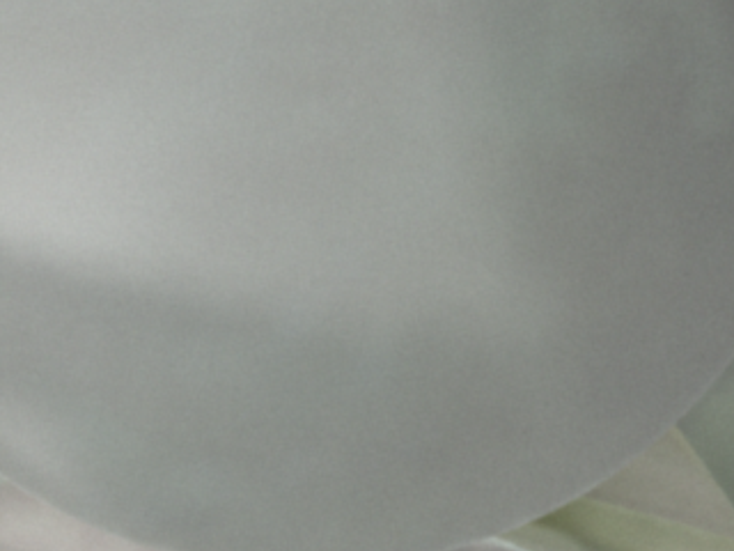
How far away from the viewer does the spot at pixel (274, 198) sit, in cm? About 9.2 centimeters from the camera.
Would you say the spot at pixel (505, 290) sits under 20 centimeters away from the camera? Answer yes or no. Yes
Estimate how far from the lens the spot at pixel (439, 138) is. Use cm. It's about 9.1 centimeters away.
